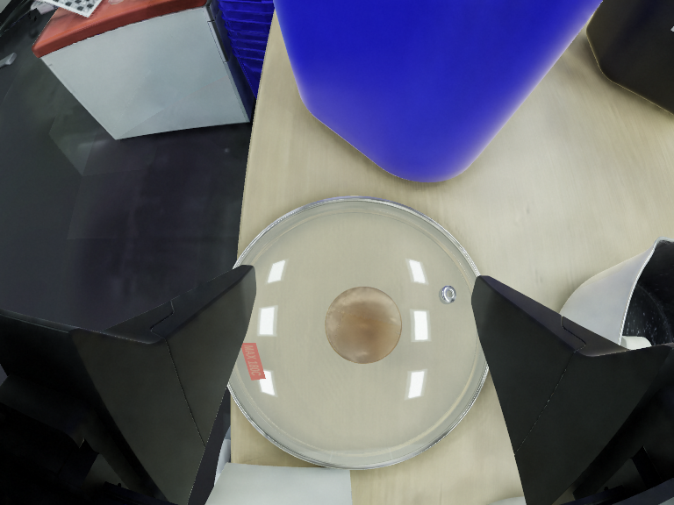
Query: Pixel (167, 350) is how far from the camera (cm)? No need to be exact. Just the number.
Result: 6
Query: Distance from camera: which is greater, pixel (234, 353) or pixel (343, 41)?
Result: pixel (343, 41)
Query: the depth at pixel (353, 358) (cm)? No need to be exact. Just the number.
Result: 15
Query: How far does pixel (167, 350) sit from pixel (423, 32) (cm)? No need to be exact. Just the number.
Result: 13
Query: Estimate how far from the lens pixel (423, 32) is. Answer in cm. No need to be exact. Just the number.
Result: 11
